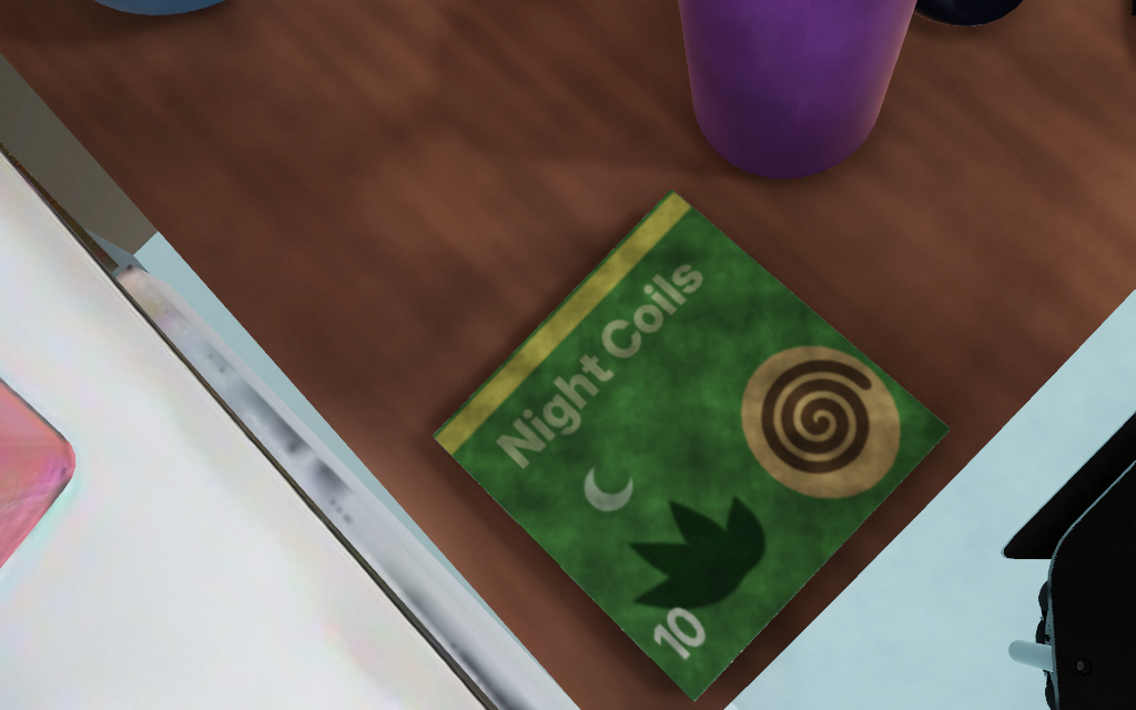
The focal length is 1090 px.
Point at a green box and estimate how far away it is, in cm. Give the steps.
Position in the image: (652, 454)
Edges: (553, 311), (822, 565)
Apparent size = √((822 - 553)² + (565 - 311)²) = 370 px
Actual size ≈ 13.9 cm
Depth = focal length × actual size / apparent size = 1090 × 13.9 / 370 = 40.9 cm
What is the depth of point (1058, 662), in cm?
79.8
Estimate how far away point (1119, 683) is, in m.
0.789
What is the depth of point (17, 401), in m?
0.222
